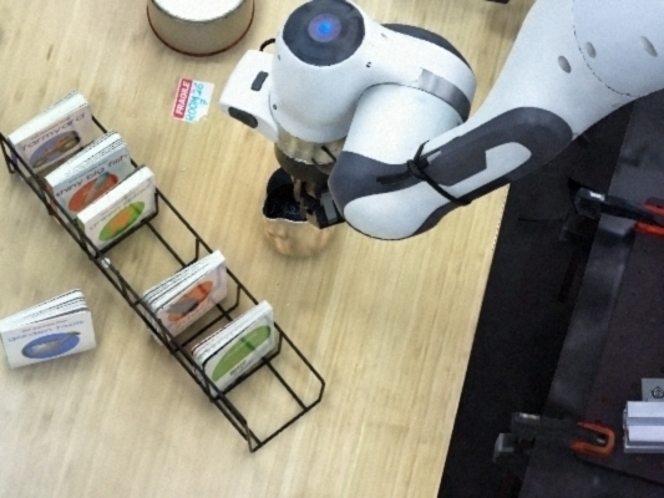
(1) Point [576, 37] is how far from the camera in feet?
Solution: Point [576, 37] lies at roughly 5.6 feet from the camera.
(2) What's the camera's distance to point [167, 208] in feet?
Solution: The z-distance from the camera to point [167, 208] is 7.6 feet.
(3) distance camera the black wire rack near [82, 234]
Use feet.
Solution: In this image, the depth of the black wire rack near [82, 234] is roughly 7.2 feet.
(4) point [244, 168] vs point [586, 29], which is further away
Solution: Looking at point [244, 168] and point [586, 29], the one further back is point [244, 168].
(5) What's the as-the-crow-flies distance from point [244, 168] to the black wire rack near [82, 234] in feet?
Solution: The Euclidean distance from point [244, 168] to the black wire rack near [82, 234] measures 0.8 feet.
(6) depth of point [8, 465]
Use feet.
Solution: The camera is separated from point [8, 465] by 7.3 feet.
